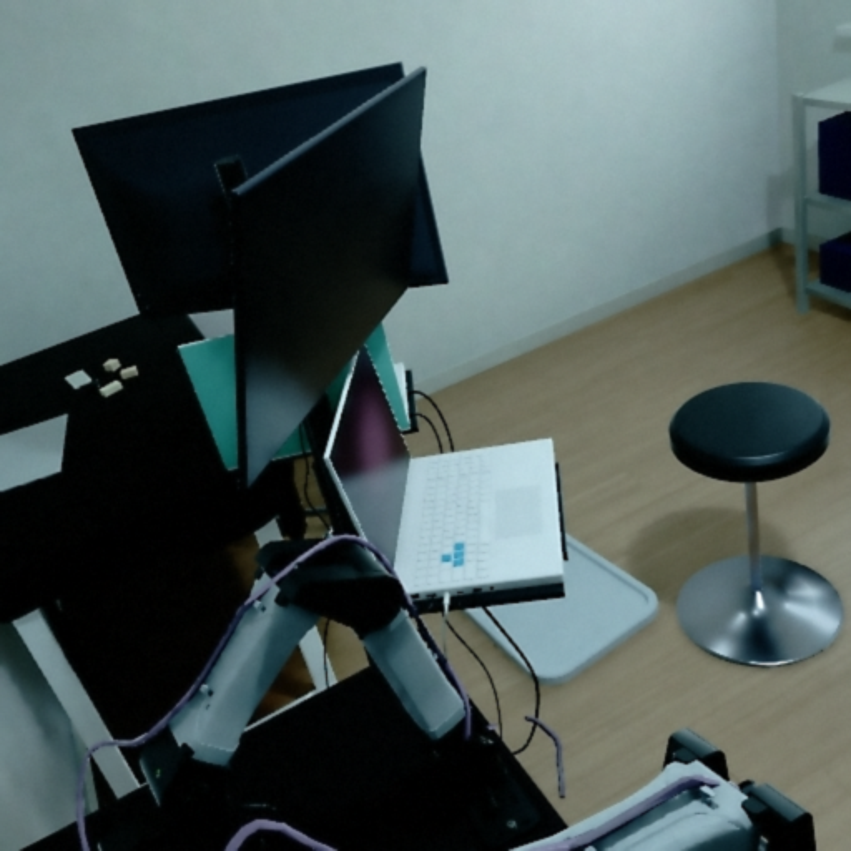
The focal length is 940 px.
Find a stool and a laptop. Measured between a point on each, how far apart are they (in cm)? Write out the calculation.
Stool: at (778, 612), depth ≈ 222.6 cm
Laptop: at (502, 536), depth ≈ 141.3 cm
Difference in the image plane ≈ 76.9 cm
Depth difference = 222.6 - 141.3 = 81.3 cm
Total distance = sqrt(difference in the image plane^2 + depth difference^2) = sqrt(76.9^2 + 81.3^2) = 111.9 cm
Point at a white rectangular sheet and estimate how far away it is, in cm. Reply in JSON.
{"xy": [47, 437], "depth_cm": 228.6}
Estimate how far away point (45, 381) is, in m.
2.608
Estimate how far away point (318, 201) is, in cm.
109.3
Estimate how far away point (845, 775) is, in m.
1.876
